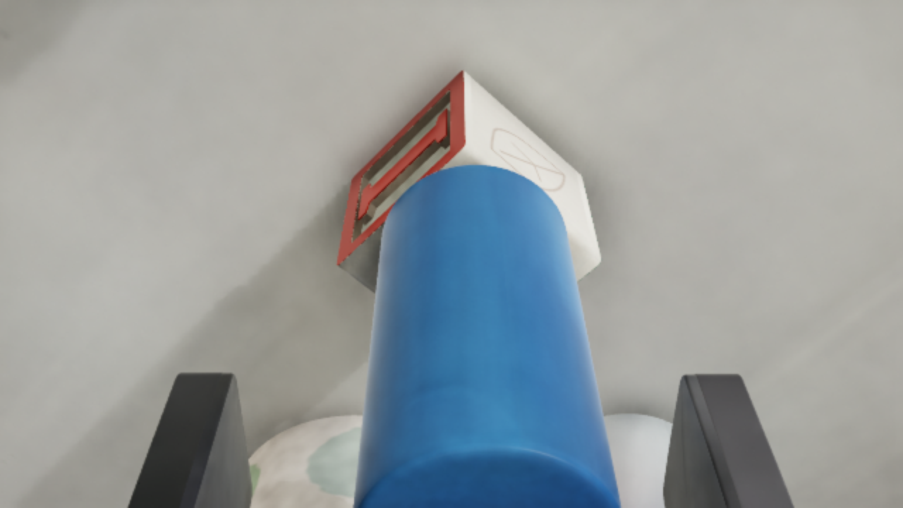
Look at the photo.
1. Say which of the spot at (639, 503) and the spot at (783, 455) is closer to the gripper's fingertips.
The spot at (639, 503)
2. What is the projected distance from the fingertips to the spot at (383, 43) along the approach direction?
About 6.6 centimetres
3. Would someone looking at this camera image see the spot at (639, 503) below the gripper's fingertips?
Yes
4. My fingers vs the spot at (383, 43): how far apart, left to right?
1.3 centimetres left
